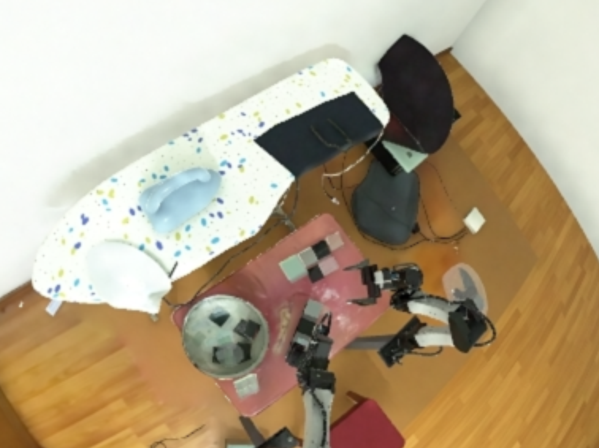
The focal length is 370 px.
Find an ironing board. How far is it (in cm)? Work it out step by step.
Location: (295, 113)
Edge pixels: (172, 140), (240, 242)
Span in the image = sqrt((240 - 172)**2 + (242 - 140)**2) = 123 px
Actual span ~ 34.2 cm
Distance = focal length * actual span / span in the image = 370 * 34.2 / 123 = 102.9 cm
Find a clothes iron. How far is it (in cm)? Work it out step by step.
Location: (183, 190)
Edge pixels: (147, 217), (217, 171)
Span in the image = sqrt((217 - 147)**2 + (217 - 171)**2) = 84 px
Actual span ~ 21.4 cm
Distance = focal length * actual span / span in the image = 370 * 21.4 / 84 = 94.3 cm
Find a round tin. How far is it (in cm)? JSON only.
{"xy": [260, 349], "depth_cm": 110.1}
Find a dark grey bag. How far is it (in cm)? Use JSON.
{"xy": [398, 206], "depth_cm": 199.9}
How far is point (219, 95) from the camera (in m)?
1.258
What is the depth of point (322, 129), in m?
1.112
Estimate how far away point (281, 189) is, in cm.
101.3
